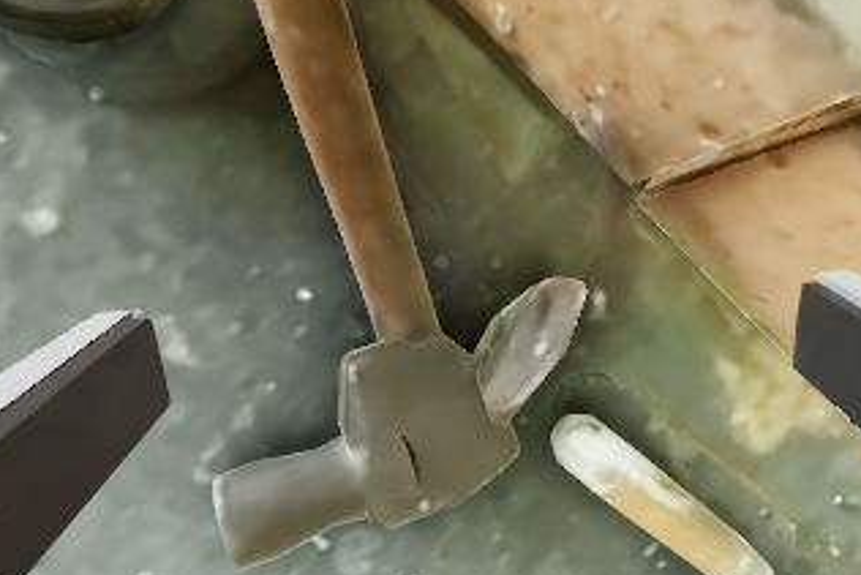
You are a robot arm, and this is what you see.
* **end effector aim correction toward the file seen at (636, 494):** 0.050 metres to the right; 0.092 metres down.
* **the file seen at (636, 494) along-axis offset from the fingertips:** 0.089 metres.
